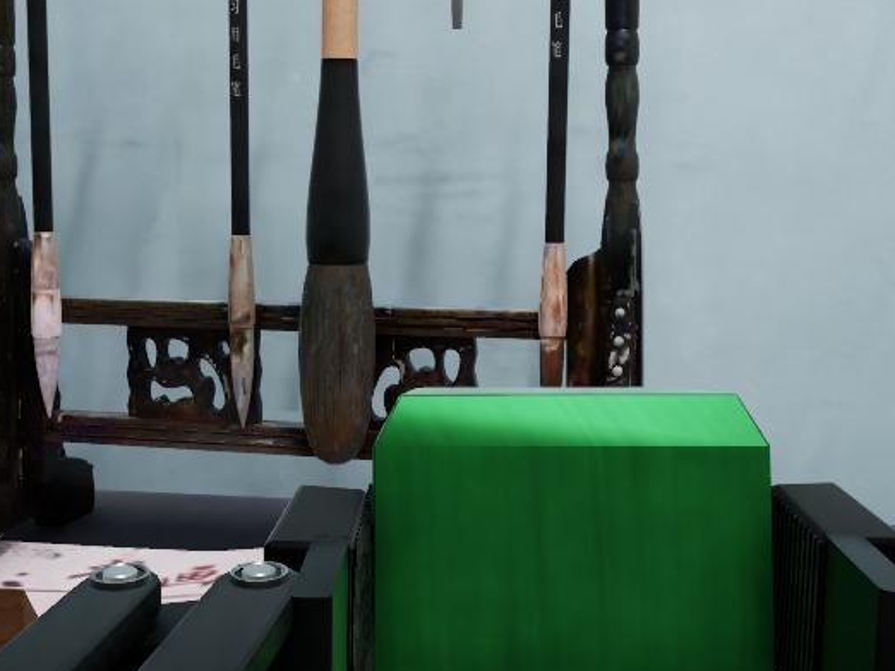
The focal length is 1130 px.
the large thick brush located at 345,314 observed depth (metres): 0.40
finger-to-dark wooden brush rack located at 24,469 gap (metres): 0.40
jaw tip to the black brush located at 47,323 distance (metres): 0.37
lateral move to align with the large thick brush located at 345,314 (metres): left by 0.05
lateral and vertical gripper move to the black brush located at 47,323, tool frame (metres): left by 0.17 and down by 0.02
